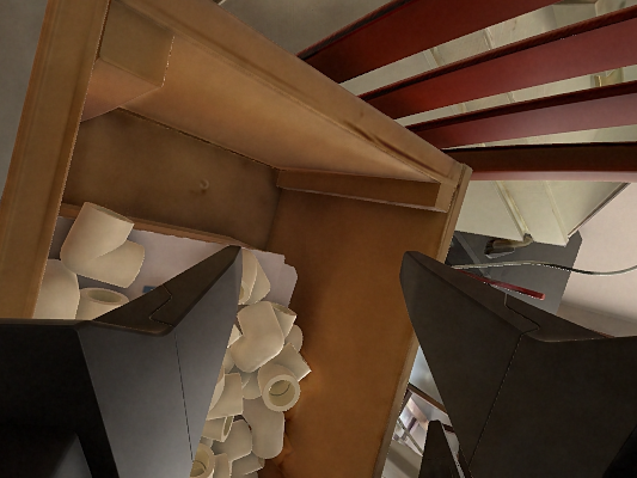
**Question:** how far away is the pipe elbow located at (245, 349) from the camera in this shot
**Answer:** 0.304 meters

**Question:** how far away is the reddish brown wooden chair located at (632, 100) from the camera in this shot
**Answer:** 0.215 meters

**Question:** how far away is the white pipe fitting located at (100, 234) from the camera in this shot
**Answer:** 0.222 meters

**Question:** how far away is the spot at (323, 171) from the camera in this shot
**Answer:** 0.419 meters

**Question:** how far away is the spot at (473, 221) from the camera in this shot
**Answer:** 0.706 meters

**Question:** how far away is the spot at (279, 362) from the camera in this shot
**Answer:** 0.322 meters

